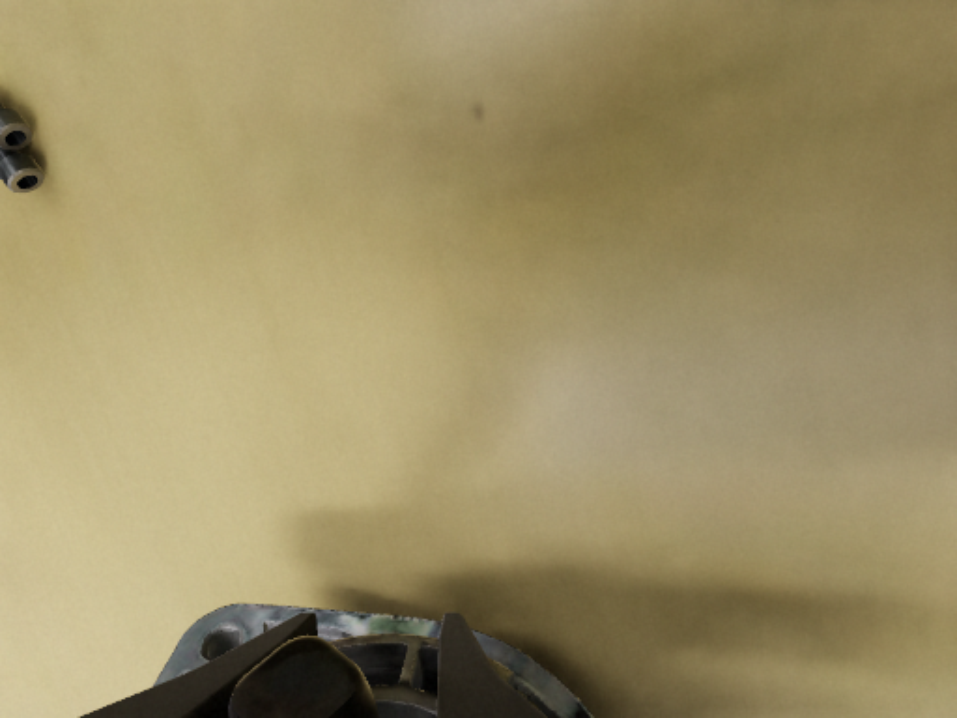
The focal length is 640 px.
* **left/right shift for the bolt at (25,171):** left: 8.8 cm
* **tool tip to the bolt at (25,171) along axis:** 5.2 cm
